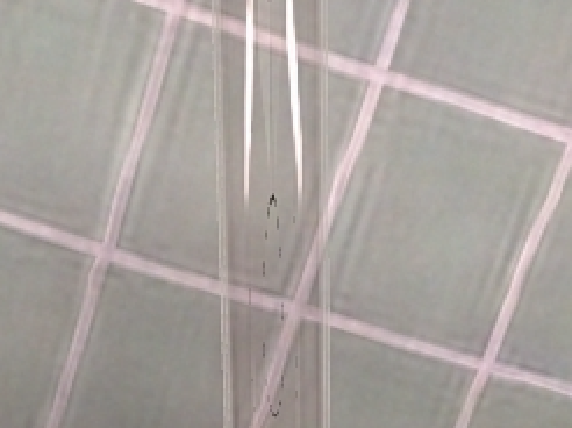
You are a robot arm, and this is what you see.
**Question:** Depth reading at the point at 524,373 (mm)? Leave out the unit.
**Answer:** 228

**Question:** What's the distance to the point at 487,250 from the camera position (mm)? Leave out the unit.
**Answer:** 220

**Question:** Give me the range from the camera to the point at 3,157. (in mm) Leave out the unit.
**Answer:** 216

**Question:** How far back from the lens is the point at 196,377 (mm)? Leave out the unit.
**Answer:** 226

